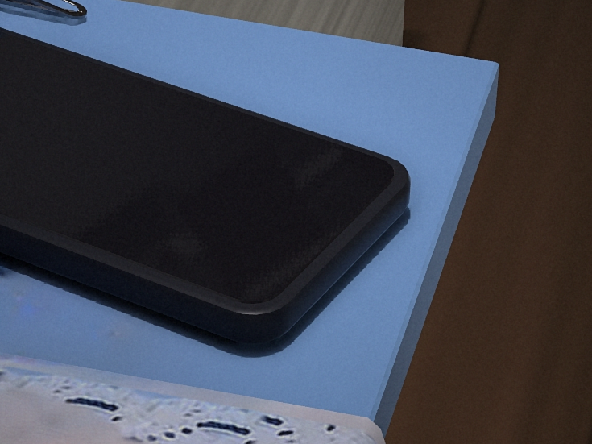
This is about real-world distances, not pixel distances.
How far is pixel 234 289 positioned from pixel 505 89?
1.582 metres

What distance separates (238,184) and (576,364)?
1.233 meters

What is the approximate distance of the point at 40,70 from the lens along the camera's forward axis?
0.611 meters

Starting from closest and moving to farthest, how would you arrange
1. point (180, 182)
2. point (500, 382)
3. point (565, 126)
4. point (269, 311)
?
1. point (269, 311)
2. point (180, 182)
3. point (500, 382)
4. point (565, 126)

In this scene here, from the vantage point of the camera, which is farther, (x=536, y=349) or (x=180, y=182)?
(x=536, y=349)

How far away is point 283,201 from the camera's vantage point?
56.4cm

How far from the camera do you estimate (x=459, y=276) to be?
186.5 cm

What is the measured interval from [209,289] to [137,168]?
0.053m

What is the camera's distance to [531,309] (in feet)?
6.010

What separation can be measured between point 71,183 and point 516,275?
132.0cm

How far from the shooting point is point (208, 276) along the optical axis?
53.8 centimetres

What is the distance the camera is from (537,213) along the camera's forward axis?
6.365 feet

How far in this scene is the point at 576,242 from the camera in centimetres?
190.7

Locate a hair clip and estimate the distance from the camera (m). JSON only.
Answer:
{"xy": [47, 6], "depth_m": 0.653}

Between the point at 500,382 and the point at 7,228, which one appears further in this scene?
the point at 500,382

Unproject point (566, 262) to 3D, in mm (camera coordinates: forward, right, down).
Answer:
(1884, 217, 32)

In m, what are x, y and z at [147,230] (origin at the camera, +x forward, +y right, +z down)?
(0.553, -0.035, 0.002)

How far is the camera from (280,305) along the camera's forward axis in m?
0.531

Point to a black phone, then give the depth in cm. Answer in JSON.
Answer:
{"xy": [218, 229], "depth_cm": 55.4}
